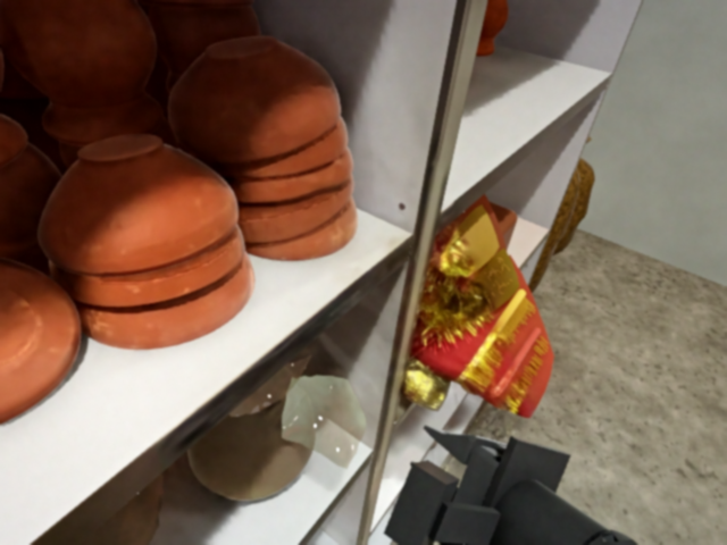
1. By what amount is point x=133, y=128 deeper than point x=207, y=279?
About 45mm further away.
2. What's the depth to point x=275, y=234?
Approximately 324mm.
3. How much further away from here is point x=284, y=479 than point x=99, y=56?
Point x=284, y=479 sits 235mm further back.
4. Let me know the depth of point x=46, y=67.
Close to 267mm.
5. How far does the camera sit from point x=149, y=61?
298mm.
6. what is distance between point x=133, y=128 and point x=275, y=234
Somewhere around 114mm.
